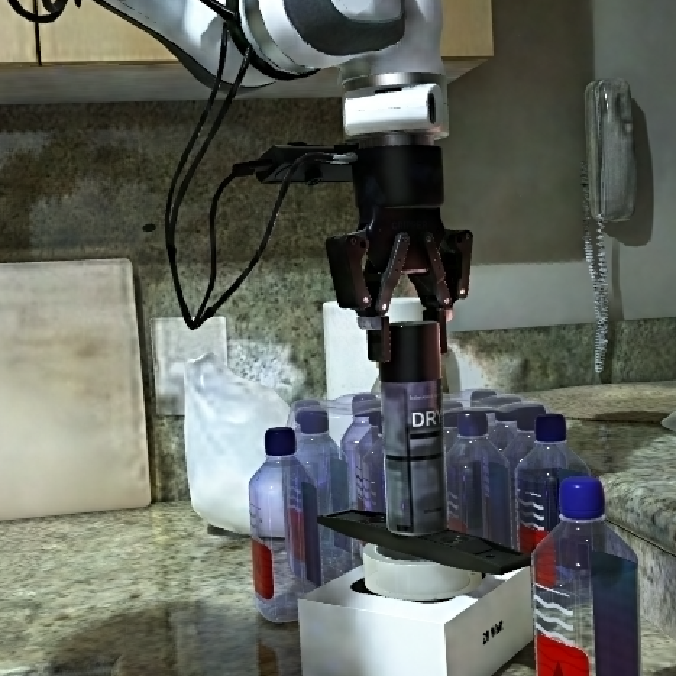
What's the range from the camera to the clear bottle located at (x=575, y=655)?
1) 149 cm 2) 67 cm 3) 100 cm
2)
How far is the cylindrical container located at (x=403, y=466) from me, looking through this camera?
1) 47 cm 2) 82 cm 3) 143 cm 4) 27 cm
2)
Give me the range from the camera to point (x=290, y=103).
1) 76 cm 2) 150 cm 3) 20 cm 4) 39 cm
2)
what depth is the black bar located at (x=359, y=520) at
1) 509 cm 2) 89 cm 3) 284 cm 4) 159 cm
2)
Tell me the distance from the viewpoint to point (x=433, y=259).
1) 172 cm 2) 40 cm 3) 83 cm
3)
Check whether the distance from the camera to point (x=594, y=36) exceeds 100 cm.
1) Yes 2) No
1)
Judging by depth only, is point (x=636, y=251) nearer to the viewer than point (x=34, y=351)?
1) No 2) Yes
1)
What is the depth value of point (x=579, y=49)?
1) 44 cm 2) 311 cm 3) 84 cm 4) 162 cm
4)
